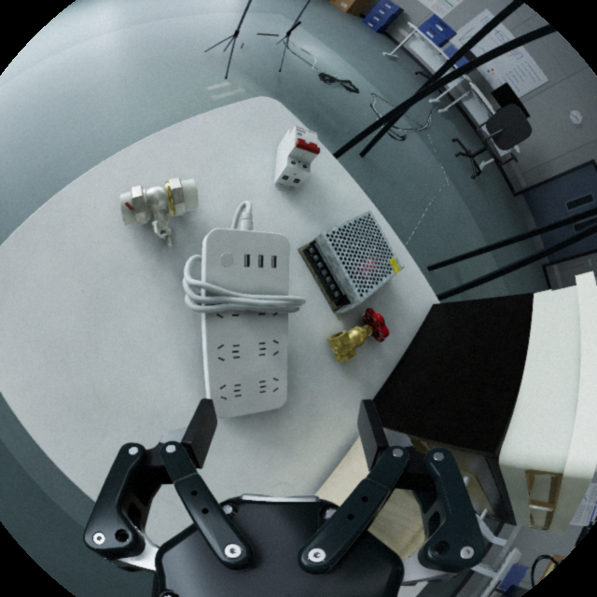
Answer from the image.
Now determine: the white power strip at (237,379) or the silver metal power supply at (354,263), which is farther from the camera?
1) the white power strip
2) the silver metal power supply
2
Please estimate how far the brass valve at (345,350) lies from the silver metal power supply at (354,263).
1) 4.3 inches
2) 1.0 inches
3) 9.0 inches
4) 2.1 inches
1
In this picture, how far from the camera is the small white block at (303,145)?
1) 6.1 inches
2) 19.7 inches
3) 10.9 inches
3
